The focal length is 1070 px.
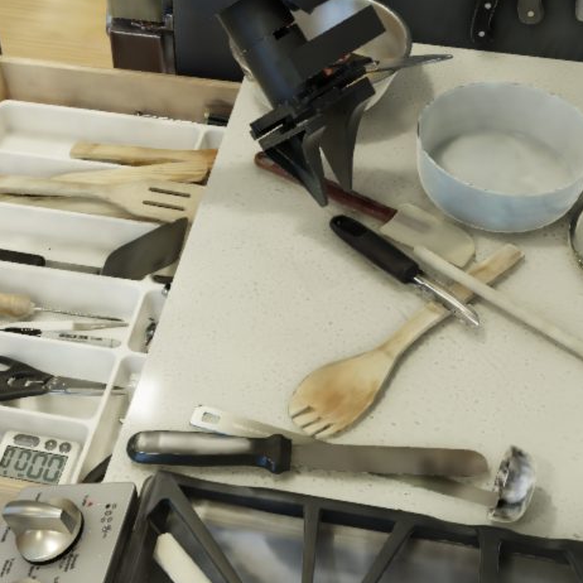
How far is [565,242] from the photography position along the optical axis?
1060 mm

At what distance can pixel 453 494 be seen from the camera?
86.0 centimetres

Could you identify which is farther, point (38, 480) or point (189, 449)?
point (38, 480)

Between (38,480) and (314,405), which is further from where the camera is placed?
(38,480)

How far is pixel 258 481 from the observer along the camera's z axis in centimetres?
86.6

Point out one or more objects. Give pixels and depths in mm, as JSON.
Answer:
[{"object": "stovetop grates", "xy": [152, 516], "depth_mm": 797}, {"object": "black handled utensil", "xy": [348, 227], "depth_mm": 1048}, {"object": "light wooden slotted turner", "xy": [138, 194], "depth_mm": 1234}, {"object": "bowl", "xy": [529, 134], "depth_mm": 1147}]

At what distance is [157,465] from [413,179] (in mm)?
430

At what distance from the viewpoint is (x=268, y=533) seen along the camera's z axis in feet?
2.674

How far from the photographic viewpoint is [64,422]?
3.401 feet

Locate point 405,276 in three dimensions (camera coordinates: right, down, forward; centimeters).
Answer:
(10.5, -1.3, 99.6)

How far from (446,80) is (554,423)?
1.581ft

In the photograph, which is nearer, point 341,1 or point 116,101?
point 341,1

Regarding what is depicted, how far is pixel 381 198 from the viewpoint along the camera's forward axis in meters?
1.098

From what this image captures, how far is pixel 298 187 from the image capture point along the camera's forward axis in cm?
110.6

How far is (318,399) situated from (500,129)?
0.408 m

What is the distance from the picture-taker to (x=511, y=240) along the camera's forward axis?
3.480 ft

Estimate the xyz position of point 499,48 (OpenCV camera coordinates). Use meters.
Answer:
(0.245, -0.287, 1.273)

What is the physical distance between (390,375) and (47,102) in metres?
0.698
